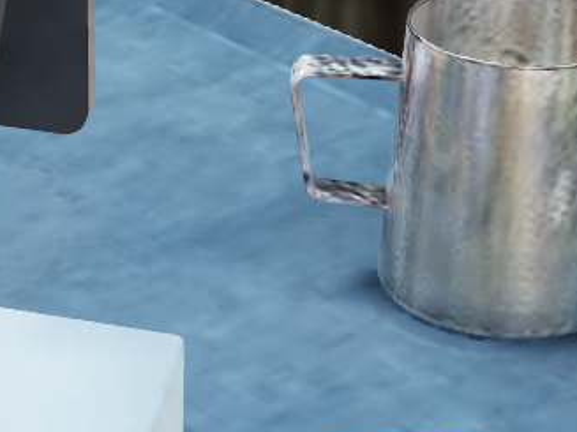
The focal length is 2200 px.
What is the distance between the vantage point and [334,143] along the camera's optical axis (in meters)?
0.692

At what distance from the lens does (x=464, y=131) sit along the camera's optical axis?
1.847ft

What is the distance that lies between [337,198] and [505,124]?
0.059 meters

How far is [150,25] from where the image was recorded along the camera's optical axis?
2.551ft

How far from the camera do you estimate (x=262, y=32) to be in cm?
76.0

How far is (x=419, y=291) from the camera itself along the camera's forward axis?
1.925 ft

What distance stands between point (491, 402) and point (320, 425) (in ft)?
0.146

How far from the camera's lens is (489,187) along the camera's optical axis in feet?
1.856

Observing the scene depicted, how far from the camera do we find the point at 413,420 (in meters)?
0.546

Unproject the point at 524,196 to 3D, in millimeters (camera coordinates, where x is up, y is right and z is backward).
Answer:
(5, 60, -565)

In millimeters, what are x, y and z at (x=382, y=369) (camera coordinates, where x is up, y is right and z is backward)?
(-39, 24, -567)

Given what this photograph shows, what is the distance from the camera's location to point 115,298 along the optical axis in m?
0.598

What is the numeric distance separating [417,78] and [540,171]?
40 millimetres

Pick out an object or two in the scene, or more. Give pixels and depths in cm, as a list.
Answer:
- silver metal pouring kettle (473, 253): 57.3 cm
